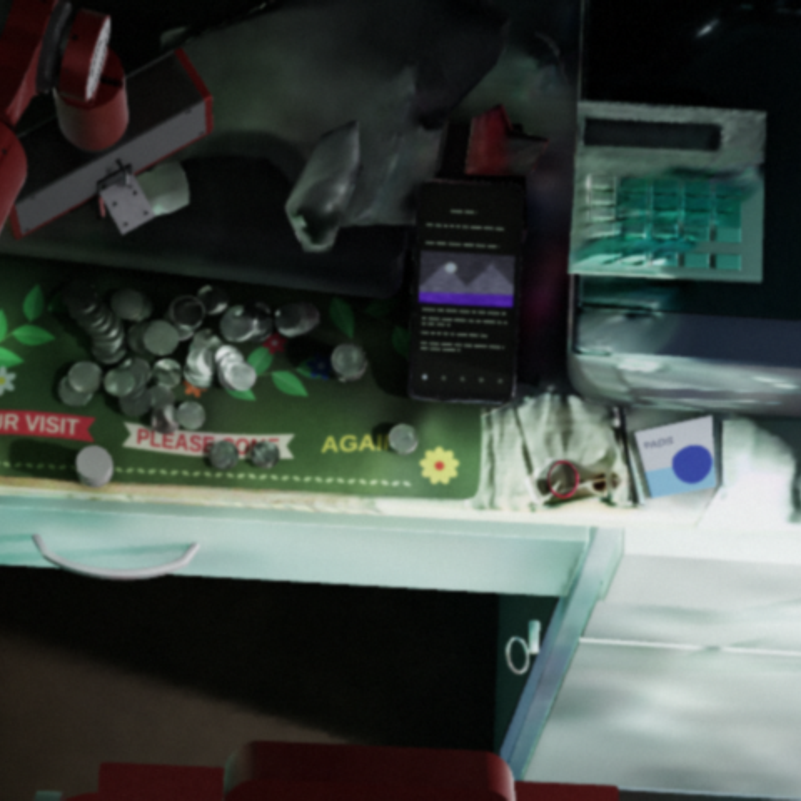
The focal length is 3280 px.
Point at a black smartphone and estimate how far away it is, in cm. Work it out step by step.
Position in the image: (486, 301)
Endpoints: (460, 401), (471, 180)
Size in pixels = √((471 − 460)² + (401 − 180)²) = 221 px
Real size ≈ 16.3 cm
Distance from the camera = focal length × real size ÷ size in pixels = 3280 × 16.3 ÷ 221 = 241.9 cm
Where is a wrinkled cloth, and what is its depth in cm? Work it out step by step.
Position in the image: (516, 434)
Endpoints: (478, 449), (624, 449)
Size in pixels = 624 − 478 = 146 px
Real size ≈ 10.6 cm
Distance from the camera = focal length × real size ÷ size in pixels = 3280 × 10.6 ÷ 146 = 238.1 cm
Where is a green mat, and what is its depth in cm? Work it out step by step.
Position in the image: (35, 428)
Endpoints: (234, 280), (234, 486)
Size in pixels = 486 − 280 = 206 px
Real size ≈ 15.8 cm
Distance from the camera = focal length × real size ÷ size in pixels = 3280 × 15.8 ÷ 206 = 251.6 cm
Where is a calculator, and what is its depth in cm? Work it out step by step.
Position in the image: (651, 161)
Endpoints: (572, 186), (764, 197)
Size in pixels = √((764 − 572)² + (197 − 186)²) = 192 px
Real size ≈ 13.3 cm
Distance from the camera = focal length × real size ÷ size in pixels = 3280 × 13.3 ÷ 192 = 227.2 cm
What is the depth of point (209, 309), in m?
2.40
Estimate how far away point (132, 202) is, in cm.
229.0
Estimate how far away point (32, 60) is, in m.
2.05
